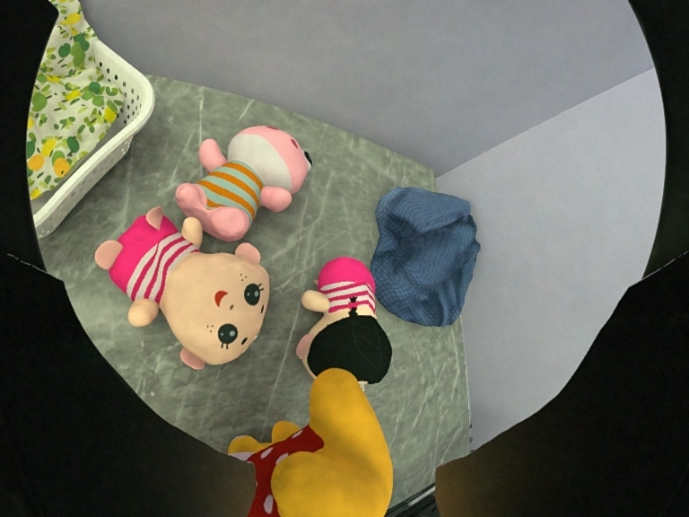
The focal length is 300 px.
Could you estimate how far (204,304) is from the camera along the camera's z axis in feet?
0.79

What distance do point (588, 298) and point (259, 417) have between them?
60.1 cm

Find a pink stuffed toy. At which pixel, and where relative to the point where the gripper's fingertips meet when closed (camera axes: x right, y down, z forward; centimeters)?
[226, 195], offset (-12.8, -13.0, 23.2)

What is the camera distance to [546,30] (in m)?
0.29

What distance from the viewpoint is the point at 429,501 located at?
420 millimetres

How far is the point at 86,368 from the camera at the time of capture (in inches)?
0.95

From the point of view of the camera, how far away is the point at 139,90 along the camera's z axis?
9.66 inches

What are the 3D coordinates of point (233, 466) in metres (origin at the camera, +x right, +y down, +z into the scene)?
(-0.028, 0.053, 0.060)

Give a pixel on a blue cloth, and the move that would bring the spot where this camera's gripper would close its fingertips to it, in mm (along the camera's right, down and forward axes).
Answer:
(425, 277), offset (143, -27, 439)

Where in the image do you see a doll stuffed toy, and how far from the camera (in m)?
(353,313), 0.361 m

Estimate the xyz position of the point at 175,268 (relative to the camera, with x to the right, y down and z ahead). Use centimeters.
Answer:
(-15.5, 0.9, 24.3)

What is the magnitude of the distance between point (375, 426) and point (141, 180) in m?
0.37

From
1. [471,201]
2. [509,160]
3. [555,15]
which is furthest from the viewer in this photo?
[471,201]

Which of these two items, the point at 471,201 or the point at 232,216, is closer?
the point at 232,216

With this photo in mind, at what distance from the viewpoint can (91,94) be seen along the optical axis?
0.21m

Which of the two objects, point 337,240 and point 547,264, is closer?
point 337,240

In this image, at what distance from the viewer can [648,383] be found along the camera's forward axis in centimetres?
1.6

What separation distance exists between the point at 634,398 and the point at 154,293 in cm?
30.3

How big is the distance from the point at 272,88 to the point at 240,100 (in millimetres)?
56

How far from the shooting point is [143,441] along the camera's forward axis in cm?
3.2
